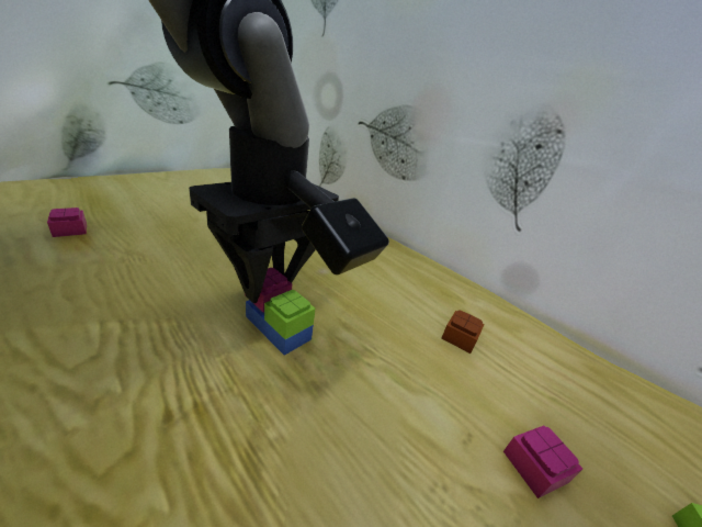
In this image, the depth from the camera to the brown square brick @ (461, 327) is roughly 12.3 in.
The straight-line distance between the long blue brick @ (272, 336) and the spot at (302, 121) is 7.1 in.
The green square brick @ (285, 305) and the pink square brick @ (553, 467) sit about 8.7 in from each other.
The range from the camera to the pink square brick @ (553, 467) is 8.0 in.
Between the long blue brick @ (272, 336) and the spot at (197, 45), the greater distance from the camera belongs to the long blue brick @ (272, 336).
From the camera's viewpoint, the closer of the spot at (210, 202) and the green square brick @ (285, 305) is the spot at (210, 202).
